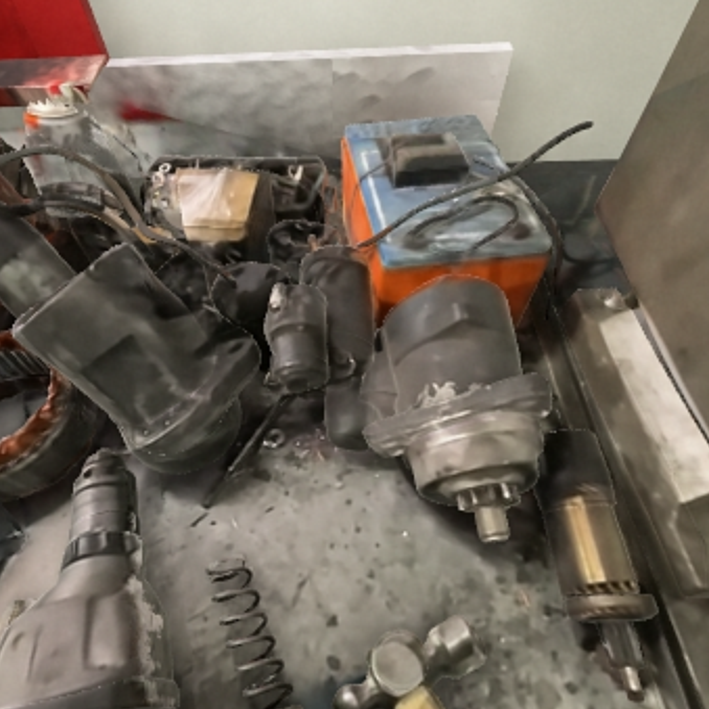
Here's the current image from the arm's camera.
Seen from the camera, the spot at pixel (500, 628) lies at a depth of 10.1 inches.
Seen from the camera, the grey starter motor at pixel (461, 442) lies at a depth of 10.0 inches.
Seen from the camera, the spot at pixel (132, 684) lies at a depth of 7.1 inches.
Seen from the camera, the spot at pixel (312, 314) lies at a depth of 11.9 inches.
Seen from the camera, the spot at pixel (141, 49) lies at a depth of 19.4 inches.
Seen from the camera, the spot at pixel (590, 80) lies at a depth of 21.6 inches.
